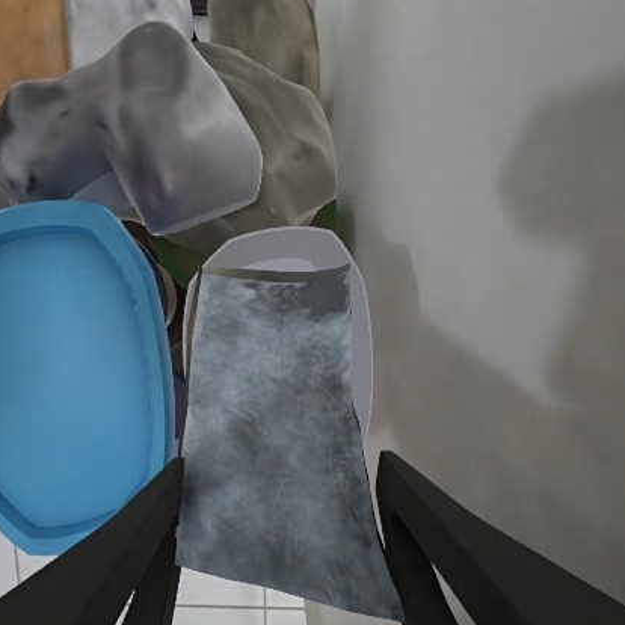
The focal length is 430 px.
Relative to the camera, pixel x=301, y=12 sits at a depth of forty-two centimetres.
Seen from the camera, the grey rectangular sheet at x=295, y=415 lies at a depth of twelve centimetres.
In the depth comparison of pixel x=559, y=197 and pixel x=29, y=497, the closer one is pixel x=559, y=197.
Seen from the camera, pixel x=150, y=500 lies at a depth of eight centimetres.
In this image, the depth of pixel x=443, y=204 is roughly eighteen centimetres.
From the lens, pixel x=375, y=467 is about twenty-six centimetres away.
